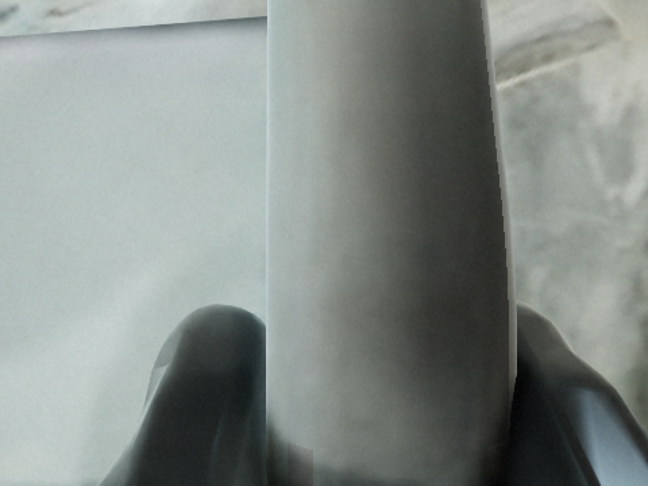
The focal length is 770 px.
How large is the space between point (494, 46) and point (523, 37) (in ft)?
0.11

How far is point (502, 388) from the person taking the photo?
2.74 inches

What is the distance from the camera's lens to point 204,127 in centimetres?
49.1

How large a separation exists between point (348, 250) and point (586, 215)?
0.76 meters

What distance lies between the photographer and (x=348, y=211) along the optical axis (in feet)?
0.23

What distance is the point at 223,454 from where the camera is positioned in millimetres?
66

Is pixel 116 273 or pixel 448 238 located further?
pixel 116 273

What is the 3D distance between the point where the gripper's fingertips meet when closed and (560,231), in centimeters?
70.7

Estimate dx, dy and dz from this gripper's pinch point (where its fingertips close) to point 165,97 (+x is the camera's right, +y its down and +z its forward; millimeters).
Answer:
(-108, -107, 397)

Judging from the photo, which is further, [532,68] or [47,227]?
[532,68]

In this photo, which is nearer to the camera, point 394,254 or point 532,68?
point 394,254

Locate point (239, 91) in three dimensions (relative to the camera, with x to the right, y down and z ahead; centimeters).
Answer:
(-5.5, -9.9, 49.8)

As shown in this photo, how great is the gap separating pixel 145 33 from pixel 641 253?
0.52m

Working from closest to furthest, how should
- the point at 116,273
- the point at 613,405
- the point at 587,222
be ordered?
the point at 613,405 < the point at 116,273 < the point at 587,222

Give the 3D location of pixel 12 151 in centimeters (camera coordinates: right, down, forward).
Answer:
(-20.1, -5.9, 49.9)

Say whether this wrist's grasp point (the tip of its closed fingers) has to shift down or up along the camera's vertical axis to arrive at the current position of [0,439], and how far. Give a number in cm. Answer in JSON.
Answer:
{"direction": "down", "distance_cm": 9.9}

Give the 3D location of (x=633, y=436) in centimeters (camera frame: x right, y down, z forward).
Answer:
(2.6, 1.6, 6.3)

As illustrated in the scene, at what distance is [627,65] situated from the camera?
2.654 ft

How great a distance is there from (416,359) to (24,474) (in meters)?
0.42

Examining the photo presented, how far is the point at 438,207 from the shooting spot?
0.228ft

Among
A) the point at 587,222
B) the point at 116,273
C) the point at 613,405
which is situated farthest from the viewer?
the point at 587,222

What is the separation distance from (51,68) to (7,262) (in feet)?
0.45

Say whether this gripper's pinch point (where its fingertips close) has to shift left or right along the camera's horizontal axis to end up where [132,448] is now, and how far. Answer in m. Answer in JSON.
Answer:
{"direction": "left", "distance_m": 0.021}

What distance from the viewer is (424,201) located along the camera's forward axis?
69mm

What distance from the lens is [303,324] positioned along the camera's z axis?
0.07 meters

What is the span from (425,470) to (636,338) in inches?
29.09

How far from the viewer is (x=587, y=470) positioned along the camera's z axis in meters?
0.06
